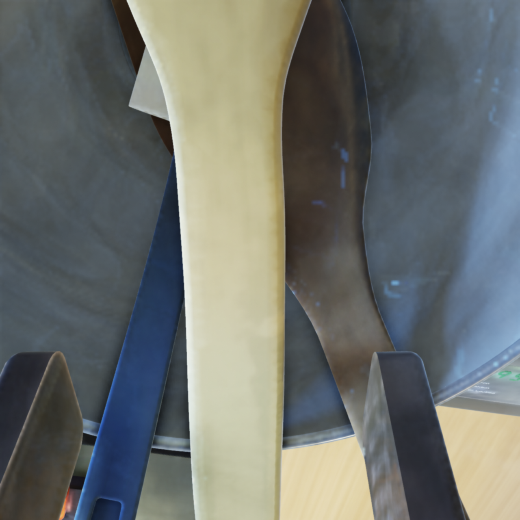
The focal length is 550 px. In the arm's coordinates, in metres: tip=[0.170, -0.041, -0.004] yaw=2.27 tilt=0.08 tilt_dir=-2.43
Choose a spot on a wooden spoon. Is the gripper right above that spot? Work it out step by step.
Wooden spoon: pixel (250, 56)
Where the gripper would land: (228, 262)
Offset right in the picture ≈ 0.005 m
Offset up in the picture ≈ 0.044 m
Picture right, in the arm's axes = (cos(yaw), sin(yaw)) = (cos(2.27), sin(2.27)) = (-0.644, 0.765)
Picture up, in the arm's axes = (-sin(yaw), cos(yaw)) = (-0.765, -0.644)
Move = offset right · picture right + offset up · picture up = 0.005 · (-0.644, 0.765) + 0.044 · (-0.765, -0.644) = (-0.037, -0.025) m
Target = tip + move = (0.170, -0.041) + (-0.037, -0.025) = (0.133, -0.066) m
Distance to move = √((-0.037)² + (-0.025)²) = 0.045 m
Lined up (within 0.02 m)? 0.045 ≥ 0.02, so no
